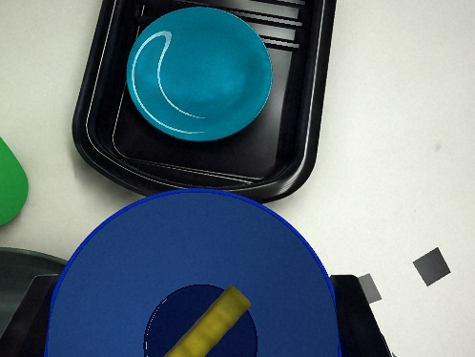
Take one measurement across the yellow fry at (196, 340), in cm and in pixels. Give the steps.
Real size ≈ 1.1 cm
Edge pixels: (187, 331), (209, 351)
Size in pixels = √((209 − 187)² + (351 − 331)²) = 30 px
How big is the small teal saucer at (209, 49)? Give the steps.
Real size ≈ 9.9 cm
Edge pixels: (149, 24), (249, 123)
Size in pixels = √((249 − 149)² + (123 − 24)²) = 141 px
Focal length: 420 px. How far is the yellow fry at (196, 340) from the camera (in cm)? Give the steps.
Depth = focal length × real size ÷ size in pixels = 420 × 1.1 ÷ 30 = 15.4 cm
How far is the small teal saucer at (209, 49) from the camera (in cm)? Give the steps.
Depth = focal length × real size ÷ size in pixels = 420 × 9.9 ÷ 141 = 29.5 cm
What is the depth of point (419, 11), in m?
0.311
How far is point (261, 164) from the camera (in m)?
0.285
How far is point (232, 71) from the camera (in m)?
0.293
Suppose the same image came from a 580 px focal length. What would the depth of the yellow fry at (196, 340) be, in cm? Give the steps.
Depth = focal length × real size ÷ size in pixels = 580 × 1.1 ÷ 30 = 21.3 cm
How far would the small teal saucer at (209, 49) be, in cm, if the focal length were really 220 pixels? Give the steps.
Depth = focal length × real size ÷ size in pixels = 220 × 9.9 ÷ 141 = 15.4 cm
